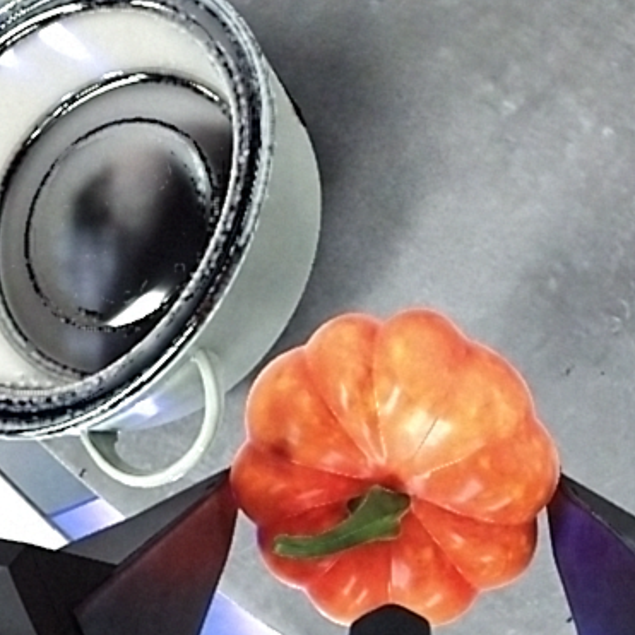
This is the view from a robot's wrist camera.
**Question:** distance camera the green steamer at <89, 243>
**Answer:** It's 0.311 meters away.

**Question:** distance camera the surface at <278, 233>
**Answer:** It's 0.234 meters away.

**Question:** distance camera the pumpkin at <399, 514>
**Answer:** It's 0.101 meters away.

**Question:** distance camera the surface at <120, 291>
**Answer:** It's 0.305 meters away.

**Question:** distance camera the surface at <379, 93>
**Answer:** It's 0.344 meters away.

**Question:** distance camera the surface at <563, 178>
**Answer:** It's 0.321 meters away.

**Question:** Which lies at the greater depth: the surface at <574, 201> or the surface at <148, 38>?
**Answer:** I think the surface at <574, 201>.

